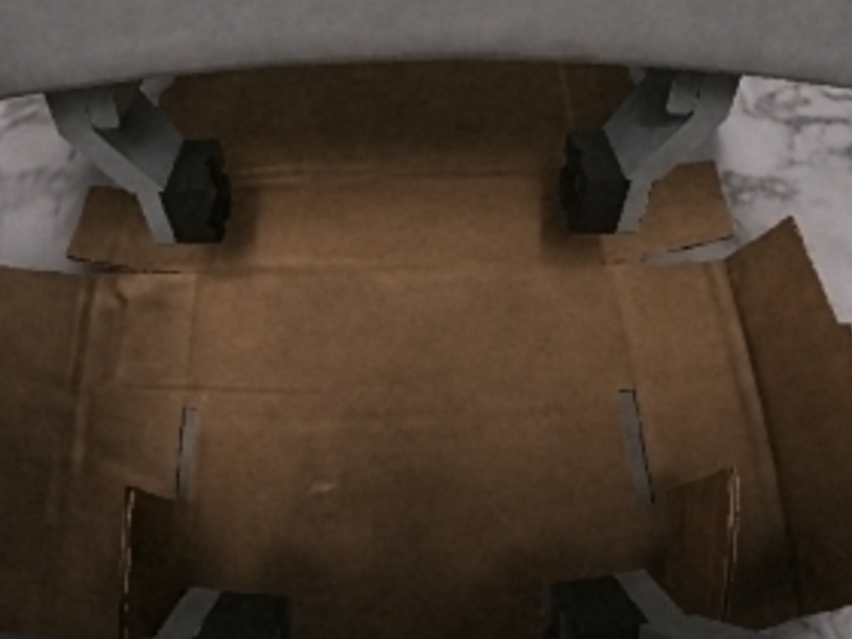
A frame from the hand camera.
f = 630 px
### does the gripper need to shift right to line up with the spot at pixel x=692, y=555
yes

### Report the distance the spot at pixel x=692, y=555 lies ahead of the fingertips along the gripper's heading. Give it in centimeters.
3 cm

